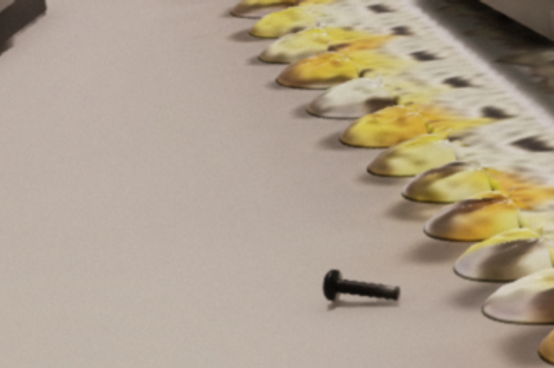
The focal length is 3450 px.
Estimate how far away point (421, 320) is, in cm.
51.0
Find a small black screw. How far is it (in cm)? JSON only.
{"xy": [366, 289], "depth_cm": 52.1}
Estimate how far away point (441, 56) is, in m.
0.678
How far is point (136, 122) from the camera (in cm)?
66.6
